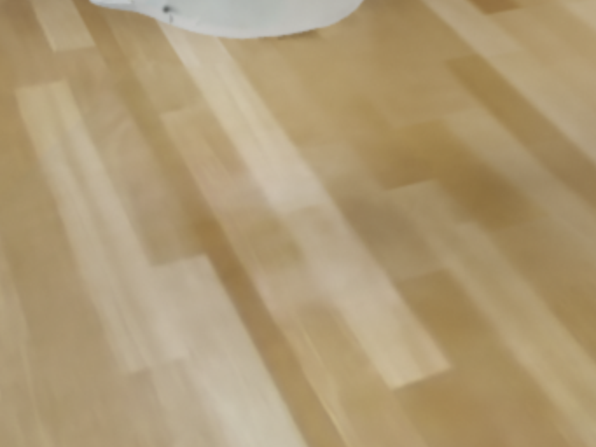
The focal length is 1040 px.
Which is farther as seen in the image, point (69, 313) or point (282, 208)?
point (282, 208)

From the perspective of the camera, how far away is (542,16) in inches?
24.83

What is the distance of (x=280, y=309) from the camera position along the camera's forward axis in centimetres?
42.9

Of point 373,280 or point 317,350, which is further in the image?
point 373,280

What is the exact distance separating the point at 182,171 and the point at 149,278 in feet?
0.25

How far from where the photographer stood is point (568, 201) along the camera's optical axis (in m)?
0.48

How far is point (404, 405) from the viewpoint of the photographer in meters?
0.39

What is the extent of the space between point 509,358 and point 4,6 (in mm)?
386

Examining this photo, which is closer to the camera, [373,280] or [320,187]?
[373,280]

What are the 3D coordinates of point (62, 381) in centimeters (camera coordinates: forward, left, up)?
(40.0, 8.7, -5.9)

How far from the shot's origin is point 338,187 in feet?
1.62

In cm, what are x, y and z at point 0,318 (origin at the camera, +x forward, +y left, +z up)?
(42.6, 11.7, -3.7)

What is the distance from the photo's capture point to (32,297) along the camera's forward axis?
1.428 feet

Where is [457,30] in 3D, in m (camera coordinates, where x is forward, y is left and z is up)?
(0.615, -0.095, 0.115)

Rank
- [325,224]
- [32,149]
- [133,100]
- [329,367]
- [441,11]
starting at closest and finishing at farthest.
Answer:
[329,367] → [325,224] → [32,149] → [133,100] → [441,11]

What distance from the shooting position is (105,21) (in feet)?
2.03

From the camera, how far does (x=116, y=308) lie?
430mm

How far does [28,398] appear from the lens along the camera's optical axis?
15.48 inches

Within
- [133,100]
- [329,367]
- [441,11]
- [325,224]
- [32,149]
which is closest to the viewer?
[329,367]

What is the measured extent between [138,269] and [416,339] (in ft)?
0.40

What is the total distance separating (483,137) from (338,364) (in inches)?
6.91

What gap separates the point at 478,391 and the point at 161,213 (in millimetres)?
169

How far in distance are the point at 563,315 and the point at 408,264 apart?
0.229ft
